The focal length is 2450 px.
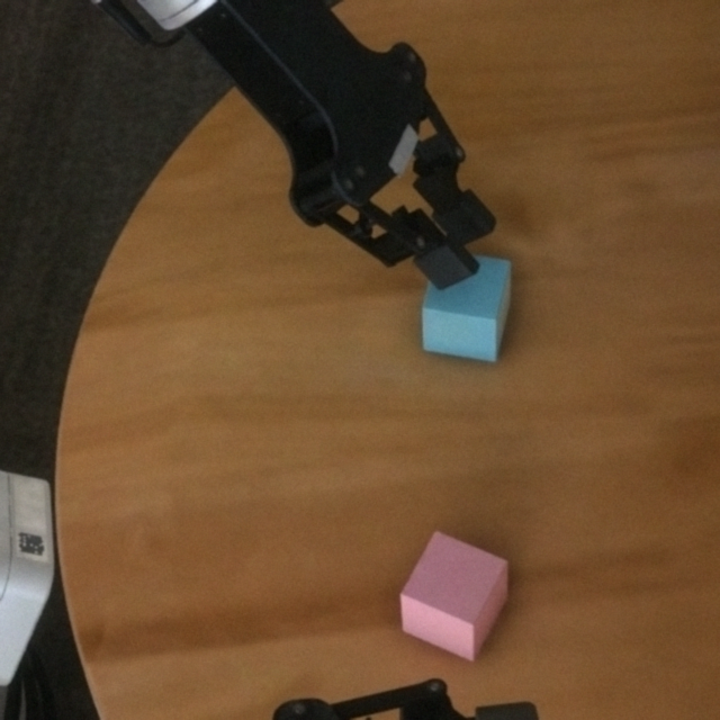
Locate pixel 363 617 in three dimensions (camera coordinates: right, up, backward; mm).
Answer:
(2, -98, -932)

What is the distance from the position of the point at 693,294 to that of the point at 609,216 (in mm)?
52

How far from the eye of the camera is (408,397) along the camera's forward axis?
0.985m

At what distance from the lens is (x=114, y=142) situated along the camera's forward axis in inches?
80.45

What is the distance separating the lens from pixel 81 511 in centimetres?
96.3

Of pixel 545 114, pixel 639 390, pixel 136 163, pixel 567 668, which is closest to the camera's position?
pixel 567 668

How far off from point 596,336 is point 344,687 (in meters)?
0.185

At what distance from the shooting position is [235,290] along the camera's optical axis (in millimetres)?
1017

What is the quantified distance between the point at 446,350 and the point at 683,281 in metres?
0.104

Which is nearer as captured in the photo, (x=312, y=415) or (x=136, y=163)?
(x=312, y=415)

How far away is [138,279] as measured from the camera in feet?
3.354

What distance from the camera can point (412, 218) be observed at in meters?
0.934

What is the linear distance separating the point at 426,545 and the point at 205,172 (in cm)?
20.6

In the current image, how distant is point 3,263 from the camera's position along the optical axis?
1.980 metres

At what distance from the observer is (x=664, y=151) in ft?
3.435

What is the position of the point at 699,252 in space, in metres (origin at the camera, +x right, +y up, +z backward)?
(0.141, 0.045, -1.017)

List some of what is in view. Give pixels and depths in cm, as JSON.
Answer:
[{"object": "pink building block", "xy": [456, 583], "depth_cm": 90.4}]

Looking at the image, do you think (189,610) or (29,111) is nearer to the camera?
(189,610)
